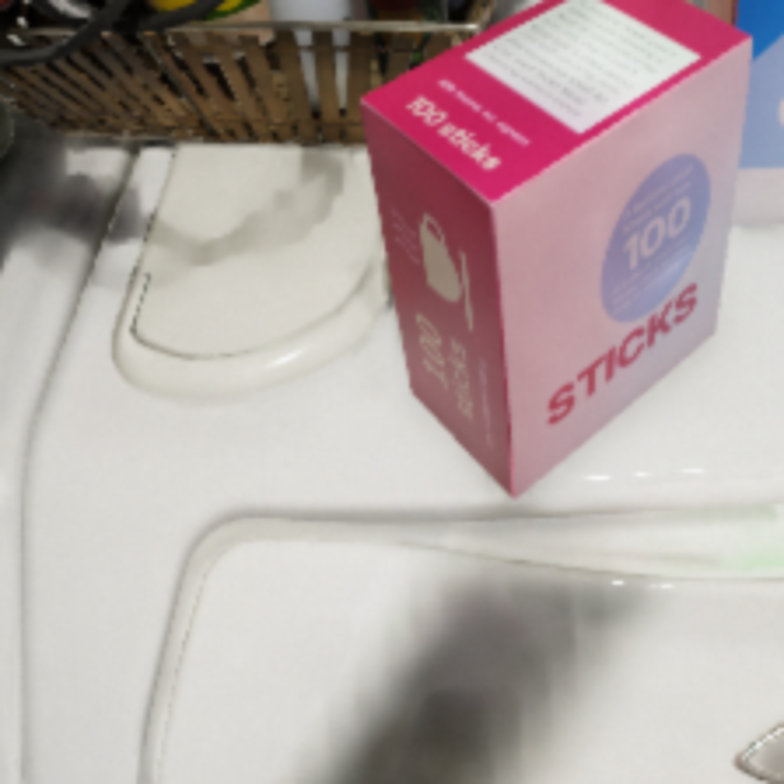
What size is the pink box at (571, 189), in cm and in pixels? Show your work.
Actual size: about 15.9 cm
Opposite edges: (399, 331), (752, 43)
Size in pixels = sqrt((752 - 399)^2 + (331 - 43)^2) = 456 px
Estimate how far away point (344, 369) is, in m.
0.417
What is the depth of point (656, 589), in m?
0.362
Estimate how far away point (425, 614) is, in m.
0.368
